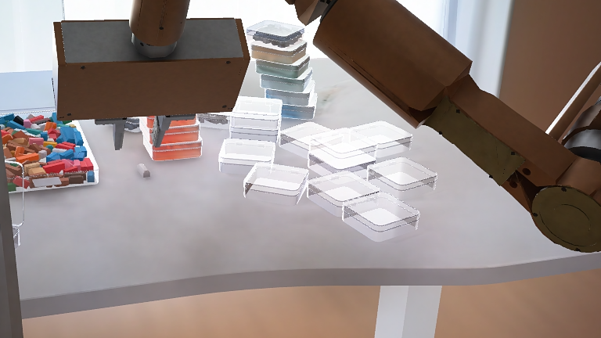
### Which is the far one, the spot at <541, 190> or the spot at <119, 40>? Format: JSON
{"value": "spot at <119, 40>"}

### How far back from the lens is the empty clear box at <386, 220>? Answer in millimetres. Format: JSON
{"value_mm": 793}

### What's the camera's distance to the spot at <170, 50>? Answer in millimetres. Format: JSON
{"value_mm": 706}

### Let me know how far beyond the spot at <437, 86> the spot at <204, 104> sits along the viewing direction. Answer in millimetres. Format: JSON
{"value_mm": 210}

